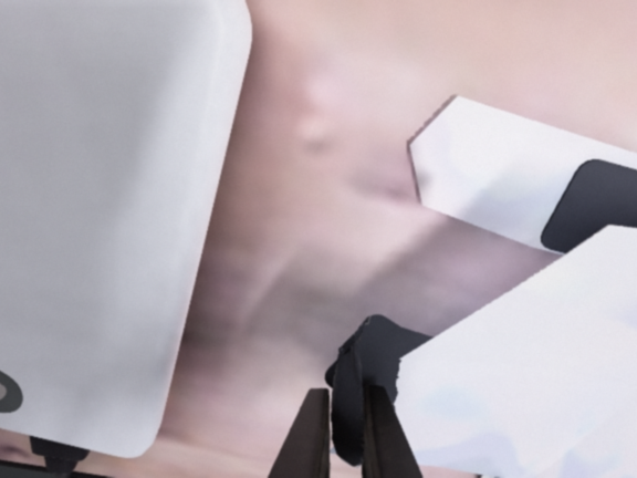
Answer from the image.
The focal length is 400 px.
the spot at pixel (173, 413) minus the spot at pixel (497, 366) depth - 4.6 centimeters
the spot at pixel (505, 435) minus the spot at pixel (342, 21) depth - 4.3 centimeters
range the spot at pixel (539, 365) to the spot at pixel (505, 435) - 3.3 centimeters
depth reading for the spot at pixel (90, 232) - 9.4 centimeters
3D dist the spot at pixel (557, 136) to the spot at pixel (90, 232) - 11.1 centimeters
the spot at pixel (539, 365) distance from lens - 11.0 centimeters
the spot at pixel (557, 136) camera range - 9.4 centimeters
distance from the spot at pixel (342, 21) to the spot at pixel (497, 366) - 9.3 centimeters
